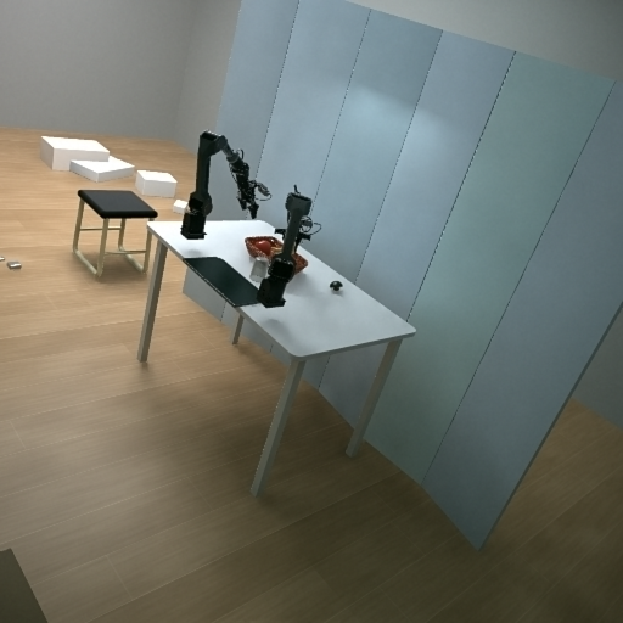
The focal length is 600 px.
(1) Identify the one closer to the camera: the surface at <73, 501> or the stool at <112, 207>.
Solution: The surface at <73, 501>.
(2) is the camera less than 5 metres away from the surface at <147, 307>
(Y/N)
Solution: Y.
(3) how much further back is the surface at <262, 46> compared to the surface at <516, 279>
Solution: Around 0.72 metres.
